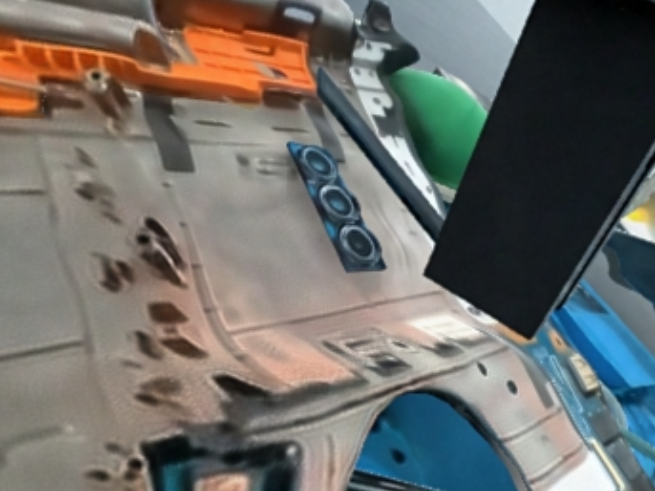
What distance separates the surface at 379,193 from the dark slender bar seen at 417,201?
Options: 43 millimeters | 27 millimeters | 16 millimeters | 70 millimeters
70 millimeters
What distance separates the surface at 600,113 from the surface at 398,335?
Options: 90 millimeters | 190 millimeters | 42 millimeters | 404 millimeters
90 millimeters
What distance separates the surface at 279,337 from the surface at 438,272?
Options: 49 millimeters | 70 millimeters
49 millimeters
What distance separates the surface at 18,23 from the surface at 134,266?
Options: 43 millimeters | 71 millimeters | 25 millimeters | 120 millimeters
71 millimeters
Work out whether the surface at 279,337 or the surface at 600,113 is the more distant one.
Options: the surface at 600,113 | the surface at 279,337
the surface at 279,337
